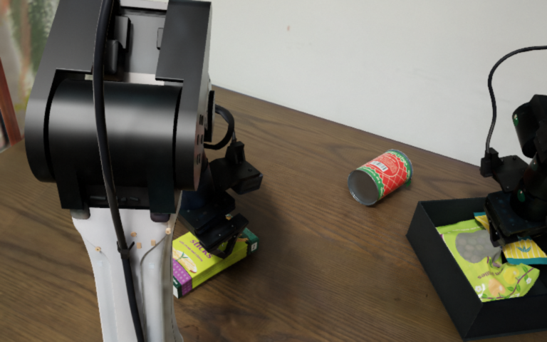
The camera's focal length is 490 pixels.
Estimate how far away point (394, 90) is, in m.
1.032
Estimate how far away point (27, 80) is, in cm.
92.6
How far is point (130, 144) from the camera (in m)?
0.267
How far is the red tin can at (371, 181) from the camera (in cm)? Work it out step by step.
True span ≈ 12.1 cm
Edges: (350, 192), (410, 162)
Apparent span = sqrt((410 - 350)^2 + (192 - 162)^2) = 67 px
Distance from the camera = focal length * true span / apparent span = 490 * 12.1 / 67 = 88.5 cm
